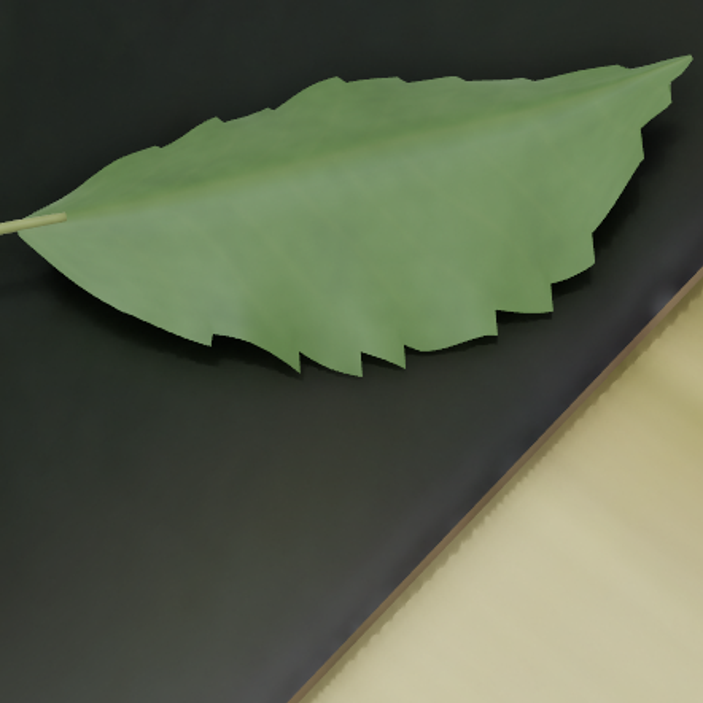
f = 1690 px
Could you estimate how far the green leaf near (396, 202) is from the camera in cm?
18 centimeters

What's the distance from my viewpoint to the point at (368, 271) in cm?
17 centimeters

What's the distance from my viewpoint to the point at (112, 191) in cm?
18 centimeters

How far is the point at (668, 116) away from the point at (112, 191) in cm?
6 centimeters

